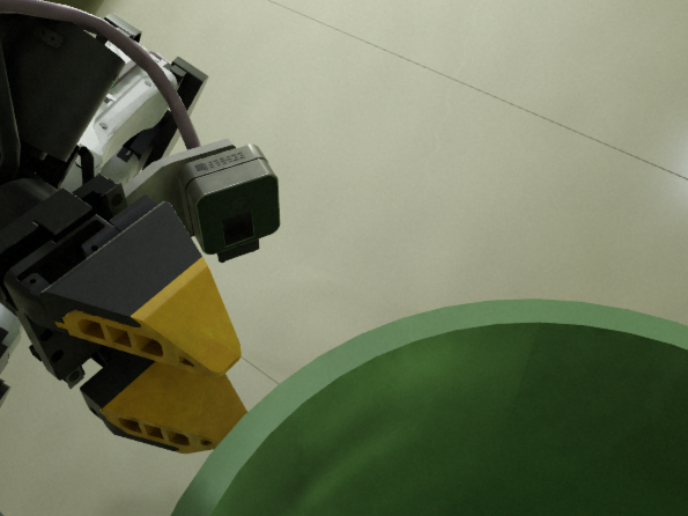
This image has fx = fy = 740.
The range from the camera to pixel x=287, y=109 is fifty-four inches.
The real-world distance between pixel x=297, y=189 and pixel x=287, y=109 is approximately six inches.
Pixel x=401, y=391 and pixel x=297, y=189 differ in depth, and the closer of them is pixel x=401, y=391.
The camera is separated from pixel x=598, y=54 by forty-seven inches.
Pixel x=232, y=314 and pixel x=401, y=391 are thirty-nine inches apart.
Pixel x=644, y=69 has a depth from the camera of forty-five inches.
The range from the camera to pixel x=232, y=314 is fifty-one inches.
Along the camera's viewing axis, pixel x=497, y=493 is sixteen inches out.
